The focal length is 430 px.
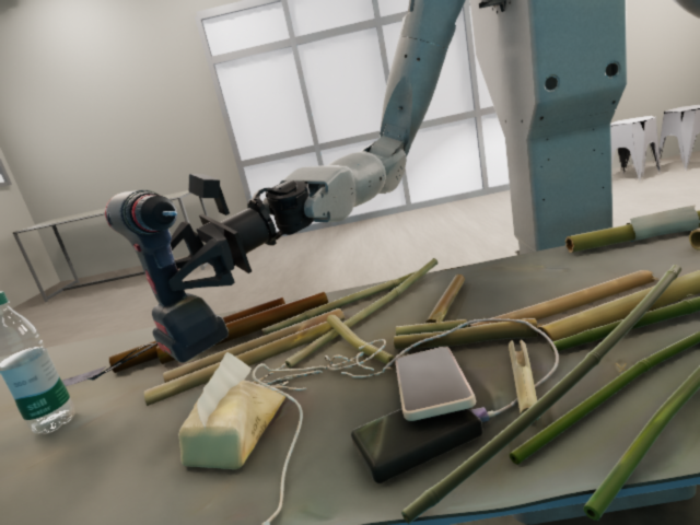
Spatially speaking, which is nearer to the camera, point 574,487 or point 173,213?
point 574,487

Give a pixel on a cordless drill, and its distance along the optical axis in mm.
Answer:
(129, 212), 466 mm

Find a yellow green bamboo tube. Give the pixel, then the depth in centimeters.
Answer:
(607, 238), 86.5 centimeters

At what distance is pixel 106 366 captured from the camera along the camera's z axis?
83.5 cm

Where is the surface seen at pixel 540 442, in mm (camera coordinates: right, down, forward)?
(191, 180, 428)

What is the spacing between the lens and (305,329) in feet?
2.524

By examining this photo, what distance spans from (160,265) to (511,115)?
0.866 m

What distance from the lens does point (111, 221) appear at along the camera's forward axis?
52.1cm

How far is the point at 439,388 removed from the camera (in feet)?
1.627

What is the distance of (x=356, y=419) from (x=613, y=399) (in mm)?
294

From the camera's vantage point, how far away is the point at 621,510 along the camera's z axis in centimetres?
119.2

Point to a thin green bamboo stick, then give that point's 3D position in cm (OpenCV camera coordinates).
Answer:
(606,343), at (31.1, 9.9, 51.9)

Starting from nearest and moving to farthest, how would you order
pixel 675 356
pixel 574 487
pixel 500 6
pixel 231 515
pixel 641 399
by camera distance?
pixel 574 487, pixel 231 515, pixel 641 399, pixel 675 356, pixel 500 6

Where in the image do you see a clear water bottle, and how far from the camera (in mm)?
(23,338), 613 mm

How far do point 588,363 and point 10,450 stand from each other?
2.634 ft

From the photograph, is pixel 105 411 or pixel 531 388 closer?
pixel 531 388

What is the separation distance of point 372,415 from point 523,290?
39.8 cm

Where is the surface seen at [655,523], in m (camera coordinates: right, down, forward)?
(0.814, 0.694, 1.140)

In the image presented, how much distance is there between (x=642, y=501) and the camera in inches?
44.55

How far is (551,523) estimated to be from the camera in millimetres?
1198

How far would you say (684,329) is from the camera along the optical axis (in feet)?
1.866
